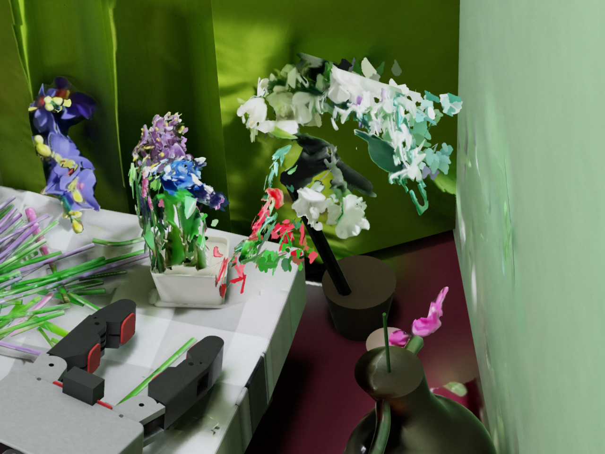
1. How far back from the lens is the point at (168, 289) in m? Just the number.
2.48
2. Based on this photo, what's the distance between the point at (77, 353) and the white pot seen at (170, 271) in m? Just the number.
0.20
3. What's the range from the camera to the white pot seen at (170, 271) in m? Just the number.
2.47
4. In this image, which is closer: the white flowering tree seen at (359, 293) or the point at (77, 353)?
point at (77, 353)
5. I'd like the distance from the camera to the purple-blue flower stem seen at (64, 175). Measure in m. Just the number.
2.60
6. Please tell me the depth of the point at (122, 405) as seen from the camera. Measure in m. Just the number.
2.25
